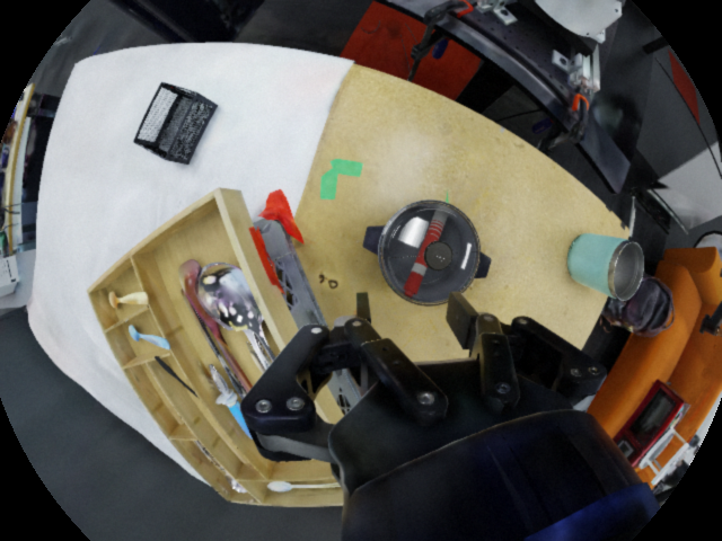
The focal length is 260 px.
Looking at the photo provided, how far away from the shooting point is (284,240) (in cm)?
34.3

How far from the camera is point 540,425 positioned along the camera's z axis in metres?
0.033

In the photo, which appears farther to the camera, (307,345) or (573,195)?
(573,195)

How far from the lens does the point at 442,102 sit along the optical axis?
31.3 centimetres

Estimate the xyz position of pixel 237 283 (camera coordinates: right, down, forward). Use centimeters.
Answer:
(-11.8, 1.2, 23.3)

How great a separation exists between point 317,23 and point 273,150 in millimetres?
1166

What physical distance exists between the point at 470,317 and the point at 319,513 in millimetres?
735

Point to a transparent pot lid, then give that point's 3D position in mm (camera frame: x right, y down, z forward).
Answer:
(428, 256), at (69, -15, 266)

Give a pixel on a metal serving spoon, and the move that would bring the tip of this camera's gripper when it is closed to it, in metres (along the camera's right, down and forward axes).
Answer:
(230, 304), offset (-0.161, 0.013, 0.070)

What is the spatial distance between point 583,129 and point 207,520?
1.057 meters

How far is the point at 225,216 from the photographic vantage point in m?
0.205

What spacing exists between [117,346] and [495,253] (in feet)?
1.929

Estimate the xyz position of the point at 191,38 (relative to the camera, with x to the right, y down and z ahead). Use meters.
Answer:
(-0.641, -0.875, 0.566)

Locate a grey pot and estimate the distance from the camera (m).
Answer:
[371, 237], 0.304 m

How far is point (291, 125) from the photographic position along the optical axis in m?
0.329

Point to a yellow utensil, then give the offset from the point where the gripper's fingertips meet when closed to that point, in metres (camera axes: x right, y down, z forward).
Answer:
[142, 296], offset (-0.274, 0.008, 0.053)

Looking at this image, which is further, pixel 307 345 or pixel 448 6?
pixel 448 6

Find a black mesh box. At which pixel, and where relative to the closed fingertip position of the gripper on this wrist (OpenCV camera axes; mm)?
(166, 86), offset (-350, -324, 102)

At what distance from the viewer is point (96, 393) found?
1.333ft

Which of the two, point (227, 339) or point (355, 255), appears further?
point (355, 255)

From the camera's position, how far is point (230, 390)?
281mm

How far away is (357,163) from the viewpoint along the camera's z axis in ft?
1.115

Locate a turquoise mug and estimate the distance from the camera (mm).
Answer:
(586, 265), 297 mm
